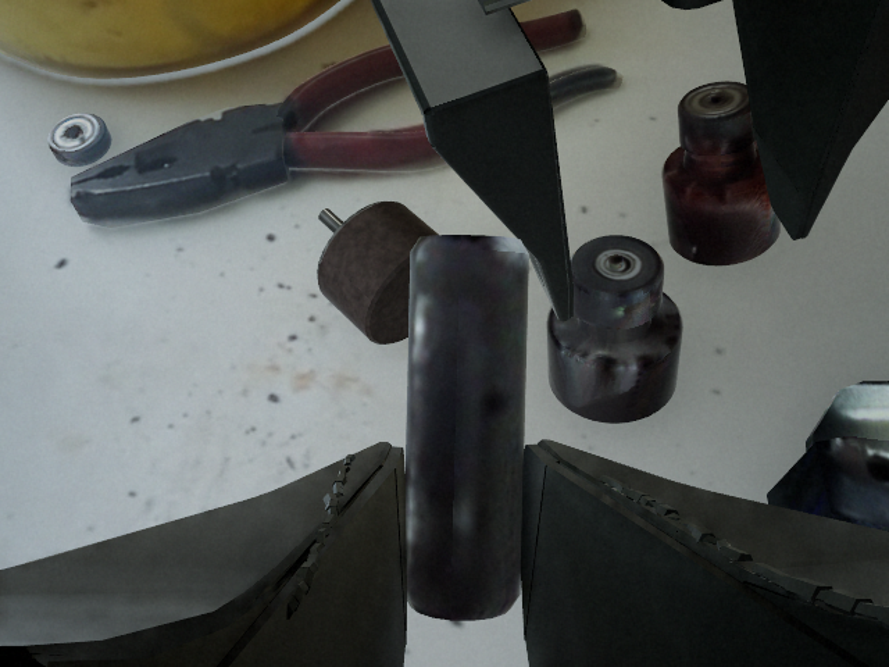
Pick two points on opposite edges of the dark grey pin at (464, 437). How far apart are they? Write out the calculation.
Physical size ≈ 3.7 cm
Endpoints: (460, 621), (470, 234)
Apparent size = √((470 - 460)² + (621 - 234)²) = 387 px
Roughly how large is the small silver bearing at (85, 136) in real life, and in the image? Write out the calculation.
Physical size ≈ 2.1 cm
Endpoints: (52, 153), (106, 126)
Apparent size = √((106 - 52)² + (153 - 126)²) = 60 px
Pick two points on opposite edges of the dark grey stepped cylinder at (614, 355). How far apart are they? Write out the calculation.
Physical size ≈ 5.2 cm
Endpoints: (614, 235), (614, 423)
Apparent size = 423 - 235 = 188 px
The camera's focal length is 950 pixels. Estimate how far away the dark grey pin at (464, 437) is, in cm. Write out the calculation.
Distance = focal length × physical size / apparent size = 950 × 3.7 / 387 = 9.1 cm
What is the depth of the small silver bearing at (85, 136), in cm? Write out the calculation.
Distance = focal length × physical size / apparent size = 950 × 2.1 / 60 = 33.2 cm
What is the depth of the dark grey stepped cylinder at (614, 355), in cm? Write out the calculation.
Distance = focal length × physical size / apparent size = 950 × 5.2 / 188 = 26.3 cm
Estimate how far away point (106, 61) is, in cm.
34.8
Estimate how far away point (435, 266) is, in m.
0.092
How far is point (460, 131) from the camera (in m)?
0.154
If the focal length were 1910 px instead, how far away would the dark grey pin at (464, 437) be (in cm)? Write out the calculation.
Distance = focal length × physical size / apparent size = 1910 × 3.7 / 387 = 18.3 cm
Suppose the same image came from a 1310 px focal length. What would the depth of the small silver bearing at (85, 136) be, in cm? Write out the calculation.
Distance = focal length × physical size / apparent size = 1310 × 2.1 / 60 = 45.9 cm
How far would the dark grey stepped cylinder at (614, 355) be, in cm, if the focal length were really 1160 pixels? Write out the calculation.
Distance = focal length × physical size / apparent size = 1160 × 5.2 / 188 = 32.1 cm
